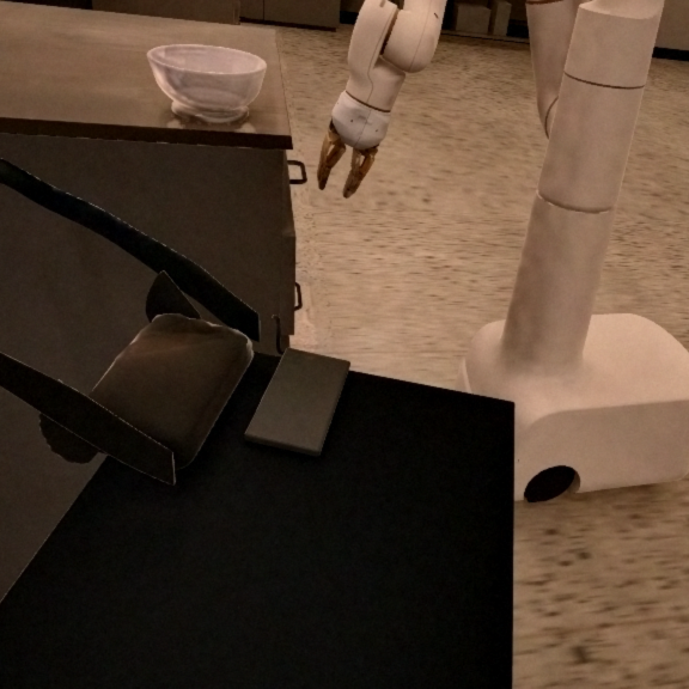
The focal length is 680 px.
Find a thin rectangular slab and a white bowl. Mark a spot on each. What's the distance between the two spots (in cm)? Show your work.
Thin rectangular slab: at (305, 378), depth ≈ 71.3 cm
White bowl: at (203, 90), depth ≈ 74.8 cm
Offset across the image ≈ 33.5 cm
Depth offset = 74.8 - 71.3 = 3.5 cm
Total distance = √(offset across the image² + depth offset²) = √(33.5² + 3.5²) = 33.7 cm
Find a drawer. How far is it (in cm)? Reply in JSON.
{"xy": [288, 293], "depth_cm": 90.0}
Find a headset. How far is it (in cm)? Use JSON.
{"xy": [181, 403], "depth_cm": 59.0}
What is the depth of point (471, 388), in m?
1.577
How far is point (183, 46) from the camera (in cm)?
82.0
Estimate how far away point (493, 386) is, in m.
1.474
